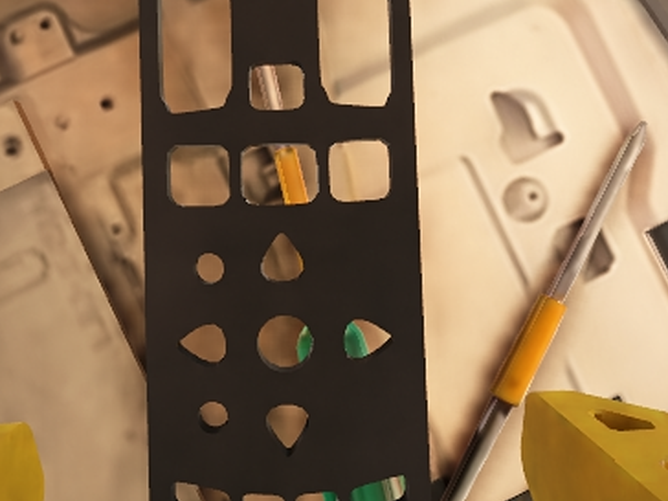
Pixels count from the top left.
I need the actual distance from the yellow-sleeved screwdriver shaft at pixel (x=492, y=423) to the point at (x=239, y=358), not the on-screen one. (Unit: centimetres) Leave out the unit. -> 12.6
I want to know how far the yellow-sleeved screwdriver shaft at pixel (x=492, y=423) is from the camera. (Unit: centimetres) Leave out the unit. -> 21.7
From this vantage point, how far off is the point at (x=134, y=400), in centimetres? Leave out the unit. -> 20.6
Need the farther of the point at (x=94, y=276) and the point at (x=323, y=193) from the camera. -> point at (x=94, y=276)
